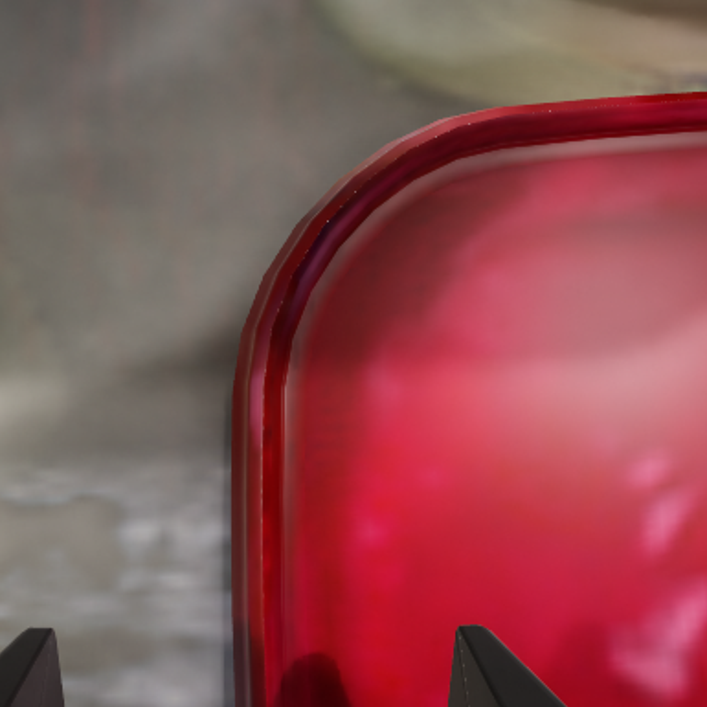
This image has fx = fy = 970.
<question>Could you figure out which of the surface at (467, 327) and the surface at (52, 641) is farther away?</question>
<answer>Seen from the camera, of the surface at (467, 327) and the surface at (52, 641) the further one is the surface at (467, 327).</answer>
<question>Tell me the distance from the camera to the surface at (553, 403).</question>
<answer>The camera sees the surface at (553, 403) at a depth of 14.4 cm.</answer>
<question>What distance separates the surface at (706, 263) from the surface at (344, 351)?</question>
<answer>The 3D distance between the surface at (706, 263) and the surface at (344, 351) comes to 5.7 cm.</answer>
